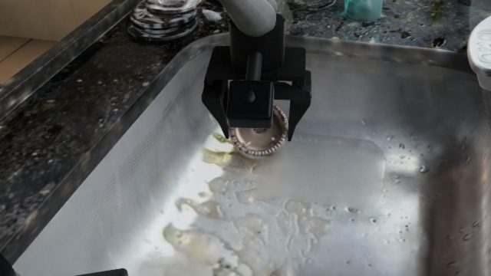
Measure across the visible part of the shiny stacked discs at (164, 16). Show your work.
True size ~ 7.7 cm
Edge pixels: (129, 14), (190, 19)
Apparent size = sqrt((190 - 129)**2 + (19 - 14)**2) = 61 px
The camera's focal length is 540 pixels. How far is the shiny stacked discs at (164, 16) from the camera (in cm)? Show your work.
Distance = focal length * true size / apparent size = 540 * 7.7 / 61 = 68.2 cm
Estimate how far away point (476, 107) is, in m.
0.588
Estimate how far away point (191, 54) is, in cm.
63.3
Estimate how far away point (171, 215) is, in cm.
57.4
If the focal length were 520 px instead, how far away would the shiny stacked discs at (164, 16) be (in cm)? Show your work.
Distance = focal length * true size / apparent size = 520 * 7.7 / 61 = 65.6 cm
